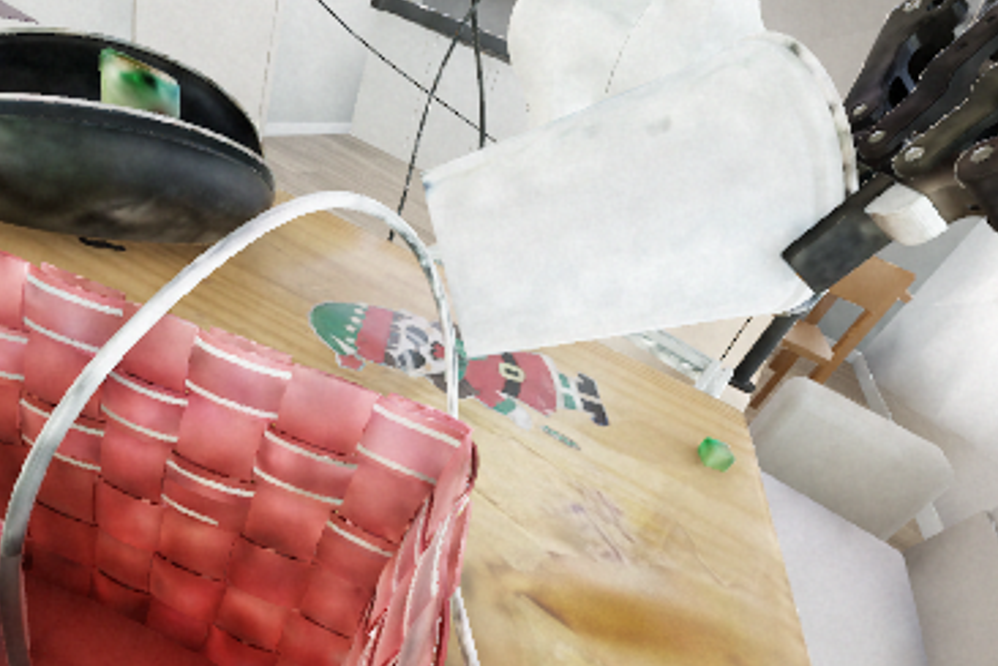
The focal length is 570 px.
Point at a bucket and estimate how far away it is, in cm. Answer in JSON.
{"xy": [704, 219], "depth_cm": 19.7}
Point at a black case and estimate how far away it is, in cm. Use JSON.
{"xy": [42, 137], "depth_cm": 23.4}
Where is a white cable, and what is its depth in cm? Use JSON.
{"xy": [9, 588], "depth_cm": 9.8}
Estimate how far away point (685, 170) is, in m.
0.195
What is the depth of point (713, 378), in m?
0.931
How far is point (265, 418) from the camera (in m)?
0.110
